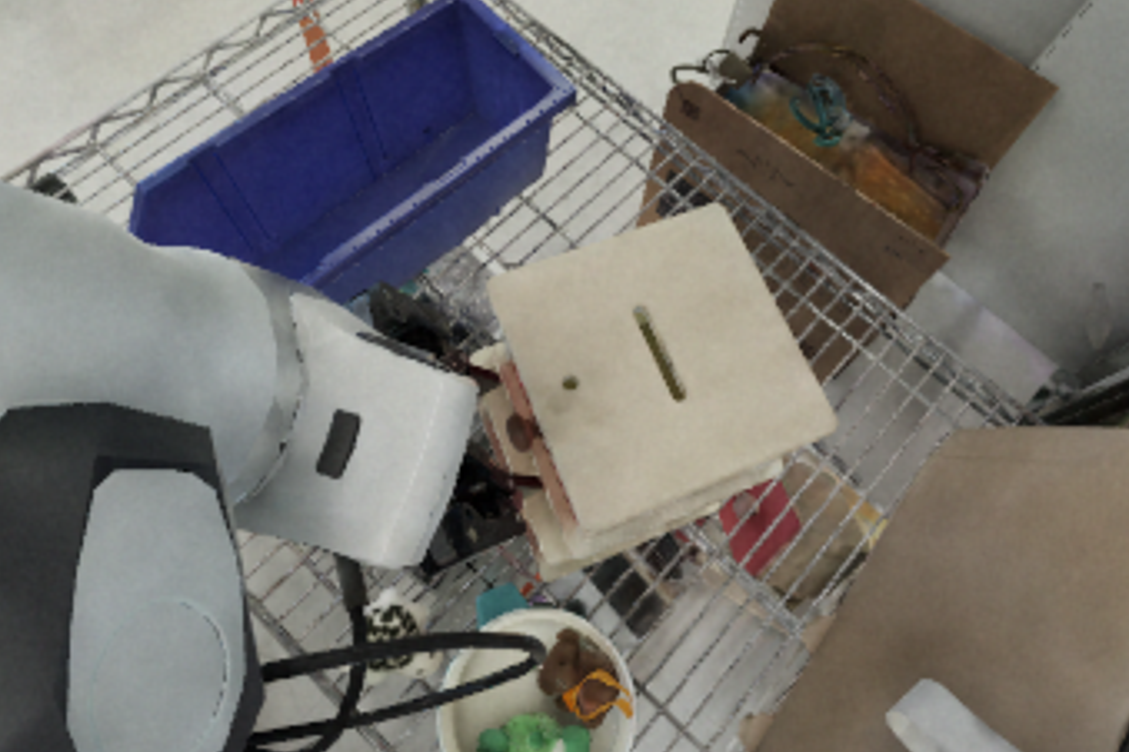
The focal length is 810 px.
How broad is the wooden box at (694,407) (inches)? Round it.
approximately 7 inches
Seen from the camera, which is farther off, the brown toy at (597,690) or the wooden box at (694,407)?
the brown toy
